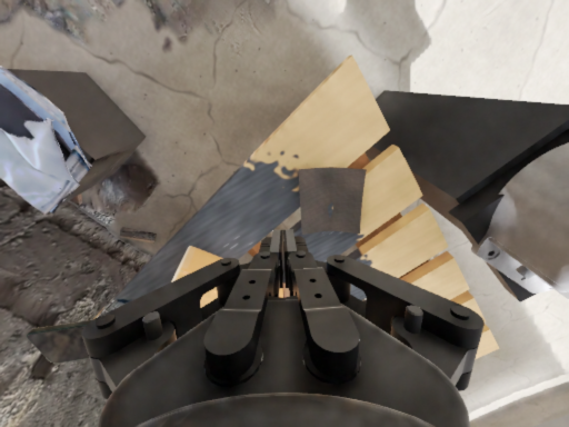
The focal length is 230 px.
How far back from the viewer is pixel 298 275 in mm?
88

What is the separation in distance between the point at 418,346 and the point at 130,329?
0.090 meters

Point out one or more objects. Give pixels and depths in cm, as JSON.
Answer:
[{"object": "dark sandpaper sheet", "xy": [348, 202], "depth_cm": 29.5}, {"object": "crumpled whitish sheet", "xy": [25, 170], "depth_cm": 42.4}]

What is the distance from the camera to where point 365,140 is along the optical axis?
0.853 feet

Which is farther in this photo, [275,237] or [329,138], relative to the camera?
[329,138]

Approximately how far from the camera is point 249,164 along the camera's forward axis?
0.266m

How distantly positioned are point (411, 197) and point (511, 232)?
10.2 cm

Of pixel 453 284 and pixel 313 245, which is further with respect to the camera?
pixel 453 284

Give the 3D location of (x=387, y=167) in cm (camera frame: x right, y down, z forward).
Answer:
(12.3, -5.5, 27.7)

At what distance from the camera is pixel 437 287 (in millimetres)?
388

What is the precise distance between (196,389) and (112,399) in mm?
19

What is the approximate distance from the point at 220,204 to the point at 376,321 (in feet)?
0.773

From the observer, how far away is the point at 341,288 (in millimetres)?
106

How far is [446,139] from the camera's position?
347 millimetres

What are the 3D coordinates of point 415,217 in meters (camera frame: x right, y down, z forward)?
(0.180, 0.005, 0.319)

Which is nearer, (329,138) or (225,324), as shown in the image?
(225,324)

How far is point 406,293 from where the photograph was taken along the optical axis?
8.4cm

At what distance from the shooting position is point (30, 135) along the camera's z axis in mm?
394
